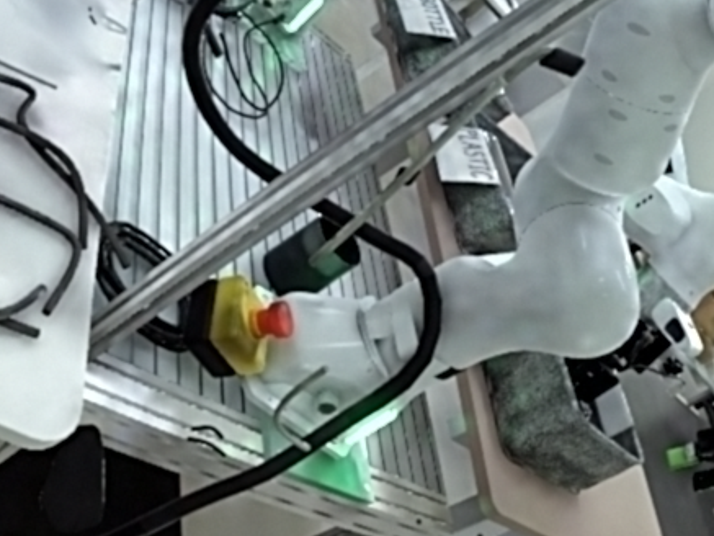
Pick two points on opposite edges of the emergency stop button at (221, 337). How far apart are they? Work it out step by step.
Actual span ≈ 9.3 cm
Opposite edges: (199, 363), (258, 294)
Apparent span = sqrt((258 - 199)^2 + (363 - 294)^2) = 91 px
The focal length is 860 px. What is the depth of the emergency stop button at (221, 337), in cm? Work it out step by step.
Depth = focal length * actual span / apparent span = 860 * 9.3 / 91 = 87.9 cm
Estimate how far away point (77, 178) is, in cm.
68.1
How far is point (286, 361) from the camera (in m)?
0.877
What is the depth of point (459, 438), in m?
1.058
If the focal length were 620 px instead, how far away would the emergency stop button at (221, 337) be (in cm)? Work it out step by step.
Depth = focal length * actual span / apparent span = 620 * 9.3 / 91 = 63.4 cm
